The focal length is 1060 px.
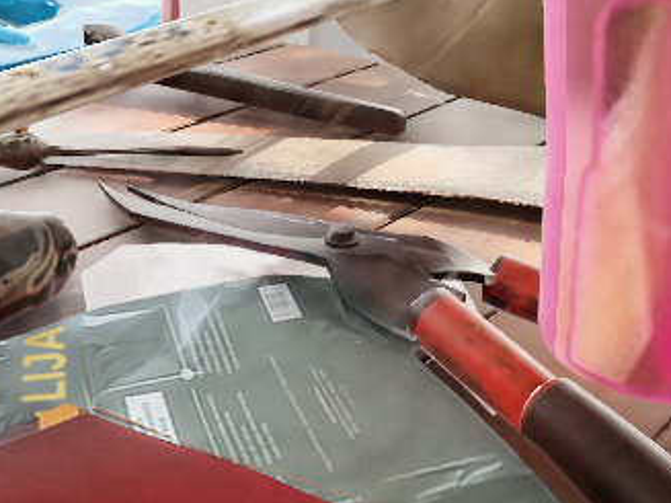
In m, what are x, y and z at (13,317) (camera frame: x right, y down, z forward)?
(-0.154, 0.032, 0.507)

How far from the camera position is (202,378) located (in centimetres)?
45.4

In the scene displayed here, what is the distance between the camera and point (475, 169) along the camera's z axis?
669 millimetres

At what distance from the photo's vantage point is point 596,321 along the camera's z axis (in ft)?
0.99

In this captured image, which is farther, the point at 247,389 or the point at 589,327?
the point at 247,389

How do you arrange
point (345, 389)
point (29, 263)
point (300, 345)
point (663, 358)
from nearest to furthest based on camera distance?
point (663, 358), point (345, 389), point (300, 345), point (29, 263)

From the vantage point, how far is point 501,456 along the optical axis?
1.277ft

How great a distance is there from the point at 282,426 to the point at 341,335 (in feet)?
0.23

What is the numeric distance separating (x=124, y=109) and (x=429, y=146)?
0.26 metres

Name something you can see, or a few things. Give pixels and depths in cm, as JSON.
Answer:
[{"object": "garden shears", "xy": [602, 460], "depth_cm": 35.9}]

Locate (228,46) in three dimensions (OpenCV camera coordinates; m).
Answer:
(-0.054, -0.103, 0.541)

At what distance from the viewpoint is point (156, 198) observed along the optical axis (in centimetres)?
62.4

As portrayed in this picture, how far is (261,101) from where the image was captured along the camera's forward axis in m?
0.81

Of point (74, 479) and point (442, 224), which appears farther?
point (442, 224)

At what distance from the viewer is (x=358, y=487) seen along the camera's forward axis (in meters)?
0.38

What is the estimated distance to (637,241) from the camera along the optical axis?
283 millimetres

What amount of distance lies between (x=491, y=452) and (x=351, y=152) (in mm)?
336

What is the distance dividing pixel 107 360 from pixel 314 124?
1.232 ft
